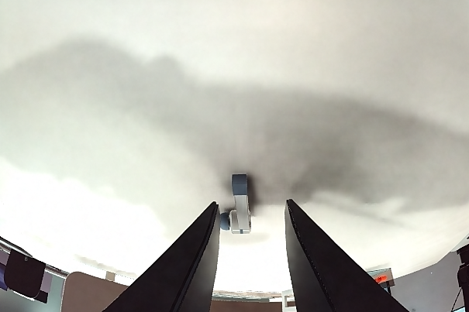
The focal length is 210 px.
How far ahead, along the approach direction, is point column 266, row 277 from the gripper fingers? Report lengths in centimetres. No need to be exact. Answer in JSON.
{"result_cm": 7}

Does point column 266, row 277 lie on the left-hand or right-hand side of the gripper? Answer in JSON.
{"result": "right"}

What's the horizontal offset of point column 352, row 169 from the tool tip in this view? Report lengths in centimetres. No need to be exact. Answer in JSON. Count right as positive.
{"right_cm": 5}

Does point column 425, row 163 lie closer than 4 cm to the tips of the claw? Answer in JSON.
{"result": false}

